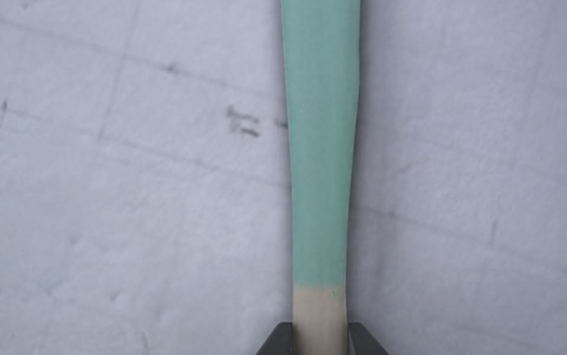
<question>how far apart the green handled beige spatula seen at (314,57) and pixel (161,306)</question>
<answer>0.067 m</answer>
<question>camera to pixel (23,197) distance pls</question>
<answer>0.122 m</answer>
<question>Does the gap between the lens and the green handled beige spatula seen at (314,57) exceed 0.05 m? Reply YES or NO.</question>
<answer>YES</answer>
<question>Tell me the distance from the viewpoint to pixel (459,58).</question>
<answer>0.119 m</answer>
